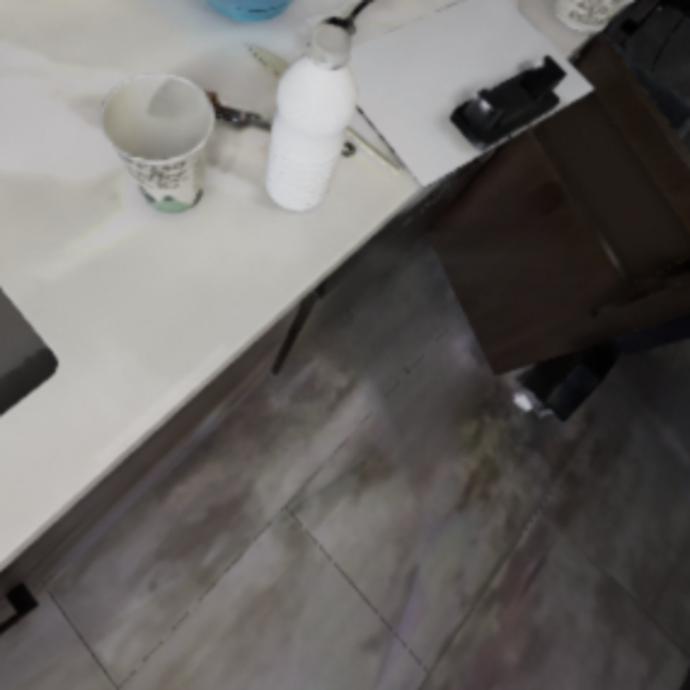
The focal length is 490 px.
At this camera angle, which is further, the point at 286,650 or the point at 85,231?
the point at 286,650

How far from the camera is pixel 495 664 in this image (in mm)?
1306

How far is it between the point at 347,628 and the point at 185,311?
3.399 ft

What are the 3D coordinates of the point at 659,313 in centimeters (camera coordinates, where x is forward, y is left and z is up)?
(81.8, -49.3, 6.5)

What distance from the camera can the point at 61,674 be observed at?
110.8 cm

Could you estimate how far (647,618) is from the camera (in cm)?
140.8

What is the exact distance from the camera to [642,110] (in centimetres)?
68.8

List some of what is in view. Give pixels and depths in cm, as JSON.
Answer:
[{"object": "white board", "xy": [485, 49], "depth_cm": 57.9}]

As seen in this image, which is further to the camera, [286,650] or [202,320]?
[286,650]

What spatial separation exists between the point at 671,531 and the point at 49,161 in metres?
1.66

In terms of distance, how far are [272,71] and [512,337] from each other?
0.89 meters

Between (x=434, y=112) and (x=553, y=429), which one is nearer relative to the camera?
(x=434, y=112)

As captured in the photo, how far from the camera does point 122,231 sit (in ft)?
1.44

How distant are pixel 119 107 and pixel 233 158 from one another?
0.14 meters

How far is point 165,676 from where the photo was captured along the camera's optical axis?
45.28 inches

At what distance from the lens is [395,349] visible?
55.26 inches

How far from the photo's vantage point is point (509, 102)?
54.8 cm

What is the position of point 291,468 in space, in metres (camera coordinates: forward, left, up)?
(1.282, 0.141, -0.278)
